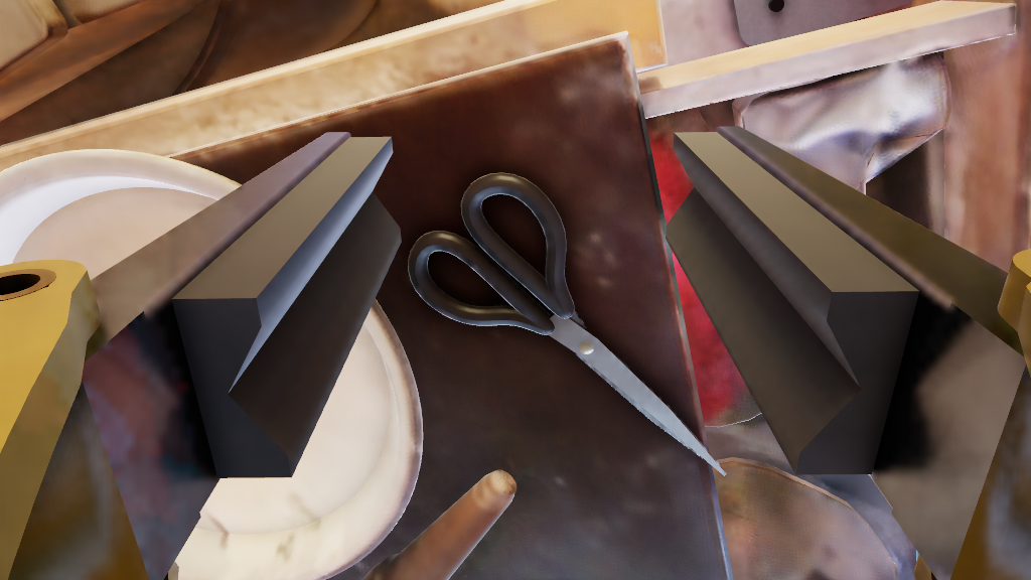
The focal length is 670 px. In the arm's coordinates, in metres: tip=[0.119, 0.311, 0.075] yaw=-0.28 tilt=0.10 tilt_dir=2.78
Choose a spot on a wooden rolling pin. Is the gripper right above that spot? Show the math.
Wooden rolling pin: pixel (446, 550)
Where the gripper would land: (567, 80)
Gap right in the image ≈ -0.055 m
Gap up in the image ≈ -0.219 m
Image right, in the arm's axes = (cos(yaw), sin(yaw)) = (cos(-0.28), sin(-0.28)) = (0.961, -0.276)
Image up, in the arm's axes = (-sin(yaw), cos(yaw)) = (0.276, 0.961)
Move = gap right · image right + gap up · image up = -0.055 · (0.961, -0.276) + (-0.219) · (0.276, 0.961) = (-0.113, -0.195) m
Goal = tip + move = (0.119, 0.311) + (-0.113, -0.195) = (0.006, 0.116) m
Length of the move = √((-0.113)² + (-0.195)²) = 0.225 m
Lined up (within 0.02 m)? 0.225 ≥ 0.02, so no
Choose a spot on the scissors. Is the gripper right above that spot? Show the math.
Scissors: pixel (524, 304)
Where the gripper would land: (567, 80)
Gap right in the image ≈ -0.017 m
Gap up in the image ≈ -0.093 m
Image right, in the arm's axes = (cos(yaw), sin(yaw)) = (cos(-0.28), sin(-0.28)) = (0.961, -0.276)
Image up, in the arm's axes = (-sin(yaw), cos(yaw)) = (0.276, 0.961)
Move = gap right · image right + gap up · image up = -0.017 · (0.961, -0.276) + (-0.093) · (0.276, 0.961) = (-0.042, -0.085) m
Goal = tip + move = (0.119, 0.311) + (-0.042, -0.085) = (0.077, 0.226) m
Length of the move = √((-0.042)² + (-0.085)²) = 0.095 m
Lined up (within 0.02 m)? 0.095 ≥ 0.02, so no
